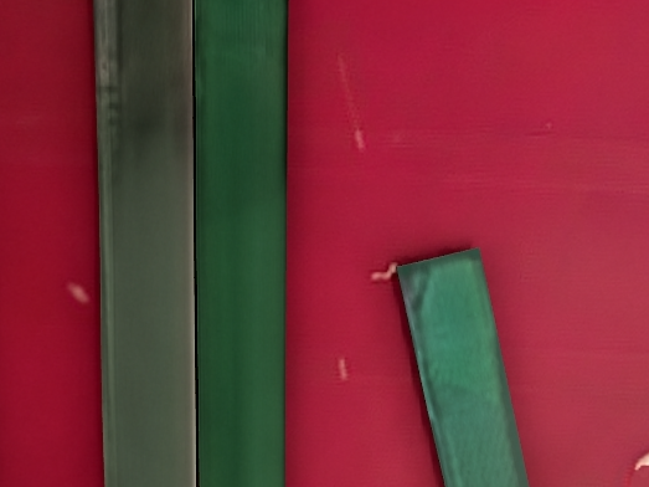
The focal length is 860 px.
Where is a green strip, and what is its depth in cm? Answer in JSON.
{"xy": [230, 259], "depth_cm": 16.1}
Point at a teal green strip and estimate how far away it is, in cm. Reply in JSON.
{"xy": [447, 357], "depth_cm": 16.4}
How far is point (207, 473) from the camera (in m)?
0.17
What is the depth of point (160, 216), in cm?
15.9
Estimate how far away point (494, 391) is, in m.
0.17
